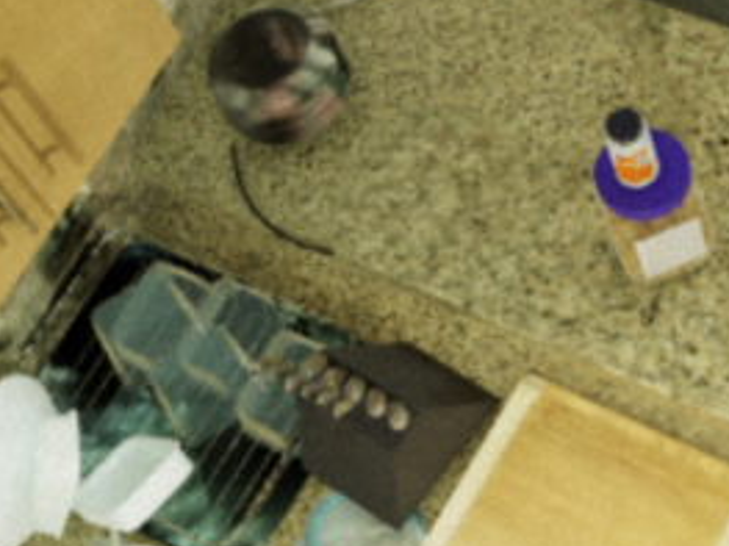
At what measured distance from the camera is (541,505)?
8.737ft

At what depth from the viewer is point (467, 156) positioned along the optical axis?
2823 mm

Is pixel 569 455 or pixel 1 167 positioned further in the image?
pixel 569 455

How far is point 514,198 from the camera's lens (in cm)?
277.5

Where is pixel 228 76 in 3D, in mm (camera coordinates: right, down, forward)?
(-177, -257, 2836)

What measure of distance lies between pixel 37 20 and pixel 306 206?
718 millimetres

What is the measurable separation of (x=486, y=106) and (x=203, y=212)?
44.5cm

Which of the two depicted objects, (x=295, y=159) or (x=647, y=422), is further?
(x=295, y=159)

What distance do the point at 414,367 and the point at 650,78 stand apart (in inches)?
18.98

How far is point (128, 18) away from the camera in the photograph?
7.656 ft

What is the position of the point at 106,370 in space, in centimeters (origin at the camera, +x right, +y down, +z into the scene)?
(-35.0, 13.1, 294.7)

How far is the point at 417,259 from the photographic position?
9.091 ft

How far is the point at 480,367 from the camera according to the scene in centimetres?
280.4

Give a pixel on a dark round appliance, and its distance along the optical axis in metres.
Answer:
[289,78], 2.811 metres

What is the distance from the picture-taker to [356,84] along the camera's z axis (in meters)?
2.923

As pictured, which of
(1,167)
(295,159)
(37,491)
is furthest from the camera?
(295,159)

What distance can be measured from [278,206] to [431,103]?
243mm

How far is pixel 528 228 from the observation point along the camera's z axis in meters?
2.749
